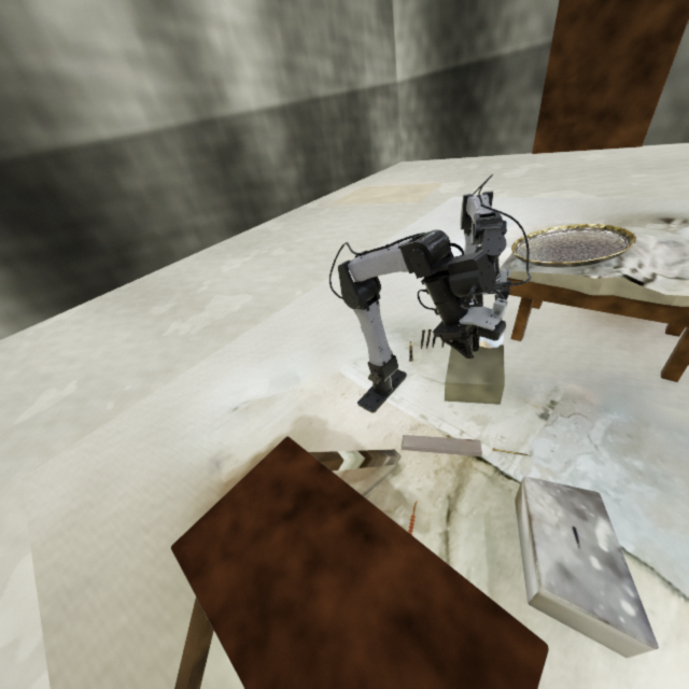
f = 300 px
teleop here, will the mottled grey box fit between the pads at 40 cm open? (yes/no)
yes
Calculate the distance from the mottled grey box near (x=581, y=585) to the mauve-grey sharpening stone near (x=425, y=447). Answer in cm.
about 38.3 cm
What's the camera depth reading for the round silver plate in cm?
about 95.6 cm
